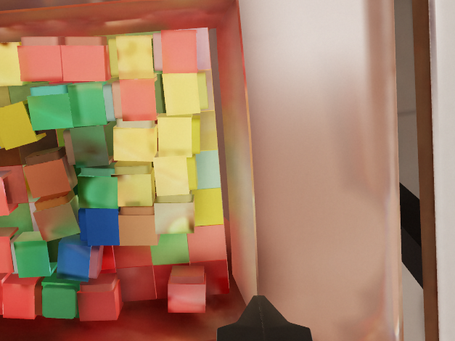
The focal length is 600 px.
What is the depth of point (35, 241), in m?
0.233
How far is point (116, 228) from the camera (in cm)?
23.3
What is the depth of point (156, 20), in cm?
22.3
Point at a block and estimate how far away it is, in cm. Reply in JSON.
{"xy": [30, 248], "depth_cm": 23.4}
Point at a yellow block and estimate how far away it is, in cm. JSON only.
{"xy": [189, 100], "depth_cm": 22.0}
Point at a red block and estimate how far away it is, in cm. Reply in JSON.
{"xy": [128, 107], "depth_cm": 22.0}
